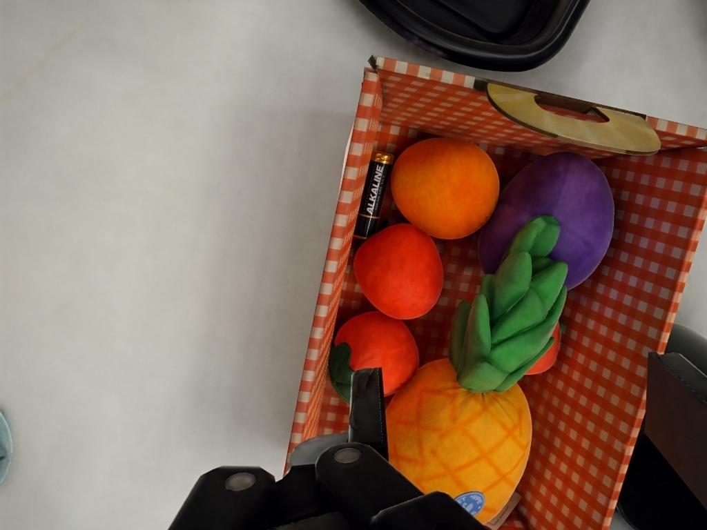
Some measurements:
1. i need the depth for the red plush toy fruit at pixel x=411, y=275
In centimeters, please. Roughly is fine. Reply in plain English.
Somewhere near 36 centimetres.
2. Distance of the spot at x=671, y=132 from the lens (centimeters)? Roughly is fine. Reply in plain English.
That's 32 centimetres.
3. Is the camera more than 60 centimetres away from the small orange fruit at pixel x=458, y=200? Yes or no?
no
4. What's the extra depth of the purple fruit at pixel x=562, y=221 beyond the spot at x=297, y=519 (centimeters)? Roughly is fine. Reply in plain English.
My estimate is 23 centimetres.
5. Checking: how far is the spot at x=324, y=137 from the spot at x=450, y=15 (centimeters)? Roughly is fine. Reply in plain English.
About 9 centimetres, straight-line.
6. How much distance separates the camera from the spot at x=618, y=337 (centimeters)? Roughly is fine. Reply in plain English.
It's 37 centimetres away.
